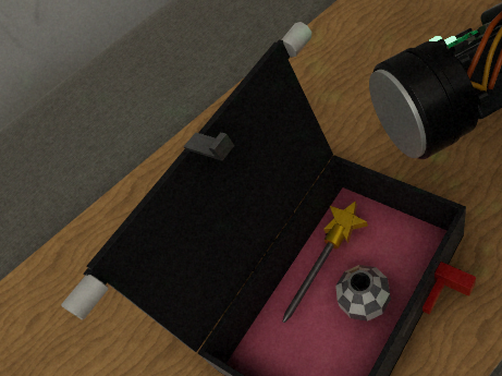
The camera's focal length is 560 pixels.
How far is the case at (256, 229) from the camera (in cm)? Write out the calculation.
Real size: about 14.2 cm
Edges: (176, 159), (400, 354)
Apparent size = sqrt((400 - 176)^2 + (354 - 159)^2) = 297 px
Distance from the camera = focal length * real size / apparent size = 560 * 14.2 / 297 = 26.8 cm
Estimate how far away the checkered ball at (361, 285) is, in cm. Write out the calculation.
Real size: about 3.0 cm
Edges: (358, 265), (367, 321)
Apparent size = sqrt((367 - 358)^2 + (321 - 265)^2) = 57 px
Distance from the camera = focal length * real size / apparent size = 560 * 3.0 / 57 = 29.5 cm
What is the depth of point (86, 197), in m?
0.409
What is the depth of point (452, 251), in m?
0.315
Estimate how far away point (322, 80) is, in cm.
41.6
